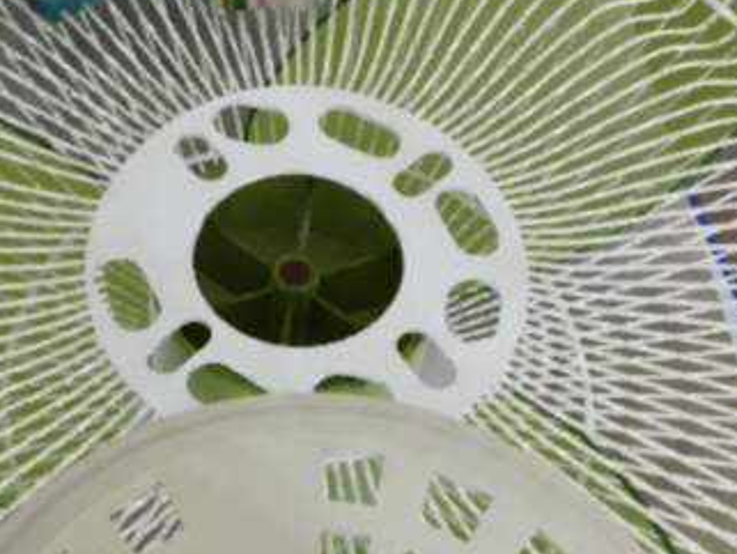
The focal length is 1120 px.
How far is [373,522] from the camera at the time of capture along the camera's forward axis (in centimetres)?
15.8

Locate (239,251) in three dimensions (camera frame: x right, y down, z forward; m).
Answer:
(-0.030, -0.006, 0.261)

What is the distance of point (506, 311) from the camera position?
0.239 m

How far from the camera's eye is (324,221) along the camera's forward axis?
0.288 meters

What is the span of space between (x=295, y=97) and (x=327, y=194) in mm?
28

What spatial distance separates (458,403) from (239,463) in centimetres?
7.6

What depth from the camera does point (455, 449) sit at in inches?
6.53

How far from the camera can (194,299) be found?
0.232 meters

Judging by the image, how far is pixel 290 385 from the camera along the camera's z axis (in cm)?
22.4

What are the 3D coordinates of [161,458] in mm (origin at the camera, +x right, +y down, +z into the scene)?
(-30, 26, 160)

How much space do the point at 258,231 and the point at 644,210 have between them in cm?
9.9

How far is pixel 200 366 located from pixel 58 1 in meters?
0.100

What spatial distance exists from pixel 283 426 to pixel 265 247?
0.423 feet

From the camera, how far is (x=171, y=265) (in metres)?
0.236

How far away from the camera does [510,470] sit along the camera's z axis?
0.165m

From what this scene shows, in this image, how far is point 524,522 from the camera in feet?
0.525

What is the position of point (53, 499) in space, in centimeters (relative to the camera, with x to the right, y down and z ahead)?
(-4.6, 3.2, 15.7)

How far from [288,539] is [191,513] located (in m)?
0.014
